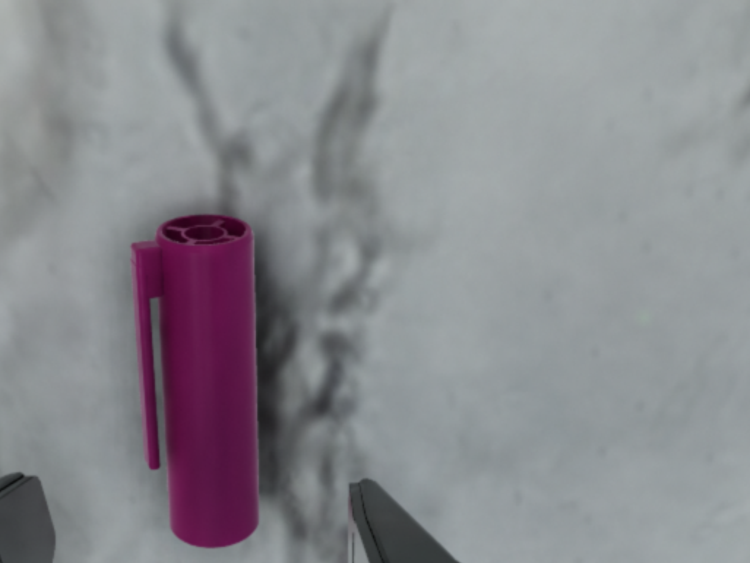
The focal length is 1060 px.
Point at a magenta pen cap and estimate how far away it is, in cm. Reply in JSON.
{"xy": [199, 322], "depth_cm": 13.1}
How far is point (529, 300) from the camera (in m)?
0.14
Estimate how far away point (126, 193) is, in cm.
13.7
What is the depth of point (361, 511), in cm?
9.7
